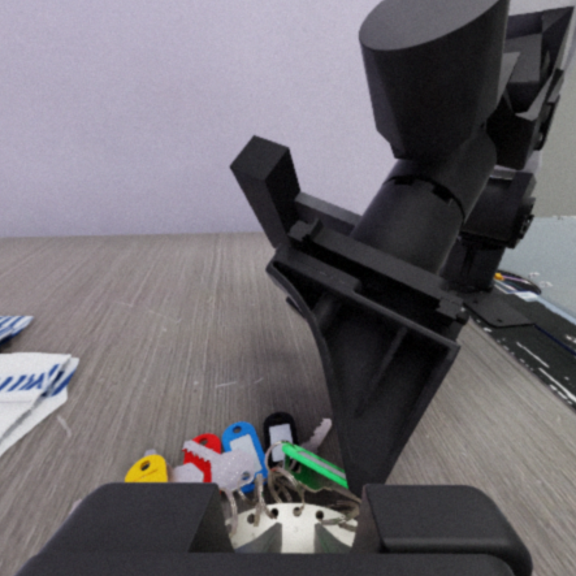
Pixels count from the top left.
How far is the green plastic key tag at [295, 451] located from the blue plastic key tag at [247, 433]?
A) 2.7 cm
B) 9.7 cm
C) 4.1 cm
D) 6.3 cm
D) 6.3 cm
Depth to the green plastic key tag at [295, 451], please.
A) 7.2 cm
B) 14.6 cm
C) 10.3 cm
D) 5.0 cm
B) 14.6 cm
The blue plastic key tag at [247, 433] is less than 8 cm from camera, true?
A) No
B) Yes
A) No
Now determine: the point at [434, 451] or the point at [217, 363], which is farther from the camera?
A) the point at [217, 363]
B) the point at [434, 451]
A) the point at [217, 363]
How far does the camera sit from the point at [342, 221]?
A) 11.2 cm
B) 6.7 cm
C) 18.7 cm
C) 18.7 cm
